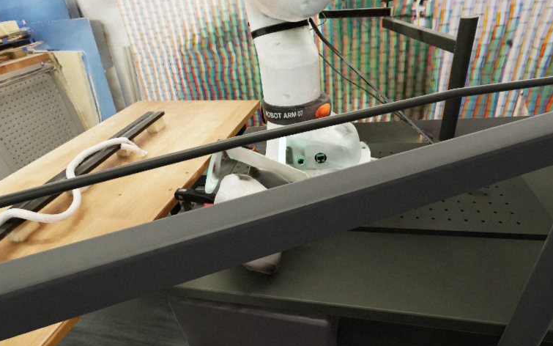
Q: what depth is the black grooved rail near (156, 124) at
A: About 112.5 centimetres.
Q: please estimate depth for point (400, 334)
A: About 97.1 centimetres.
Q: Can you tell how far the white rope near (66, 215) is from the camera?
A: About 70.4 centimetres.
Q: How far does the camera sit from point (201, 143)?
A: About 102.7 centimetres.
